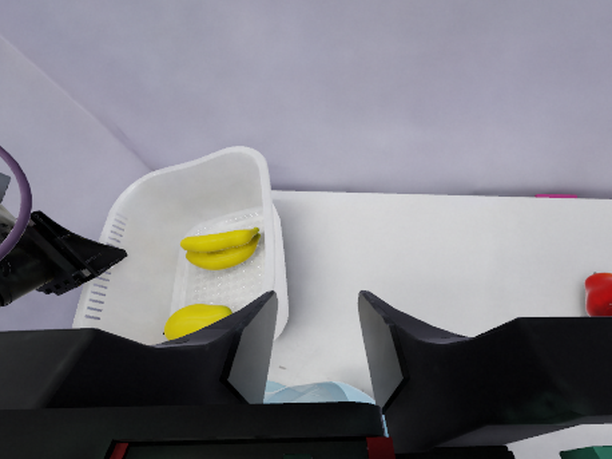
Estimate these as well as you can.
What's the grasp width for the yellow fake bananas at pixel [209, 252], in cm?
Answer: 6.8
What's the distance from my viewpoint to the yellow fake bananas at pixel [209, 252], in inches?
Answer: 18.8
